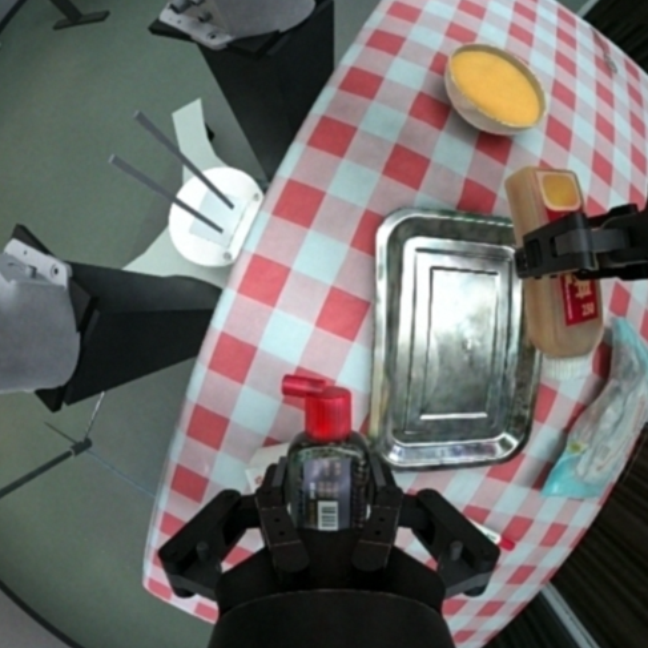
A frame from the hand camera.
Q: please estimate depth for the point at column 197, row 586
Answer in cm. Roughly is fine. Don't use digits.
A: nine centimetres
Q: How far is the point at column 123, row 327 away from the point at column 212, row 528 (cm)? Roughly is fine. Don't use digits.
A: thirty-five centimetres
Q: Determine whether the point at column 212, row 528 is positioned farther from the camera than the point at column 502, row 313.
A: no
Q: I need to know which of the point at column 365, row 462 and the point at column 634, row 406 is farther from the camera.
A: the point at column 634, row 406
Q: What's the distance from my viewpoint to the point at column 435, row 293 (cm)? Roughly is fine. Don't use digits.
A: twenty-nine centimetres
